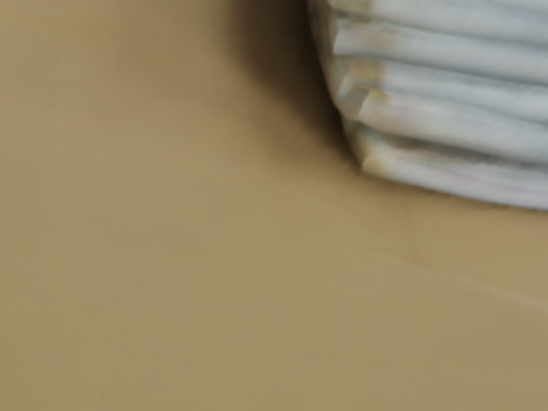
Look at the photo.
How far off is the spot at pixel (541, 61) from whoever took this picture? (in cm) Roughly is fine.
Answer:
Around 33 cm.
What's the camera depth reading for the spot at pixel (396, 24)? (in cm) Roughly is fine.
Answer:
Looks like 33 cm.
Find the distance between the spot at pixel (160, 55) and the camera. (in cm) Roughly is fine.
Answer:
I'd say 36 cm.
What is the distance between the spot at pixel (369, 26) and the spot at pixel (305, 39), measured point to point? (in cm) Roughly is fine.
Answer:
Approximately 6 cm.
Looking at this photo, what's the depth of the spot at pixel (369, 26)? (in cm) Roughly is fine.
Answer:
The spot at pixel (369, 26) sits about 32 cm away.
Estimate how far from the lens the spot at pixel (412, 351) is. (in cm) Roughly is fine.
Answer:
28 cm.
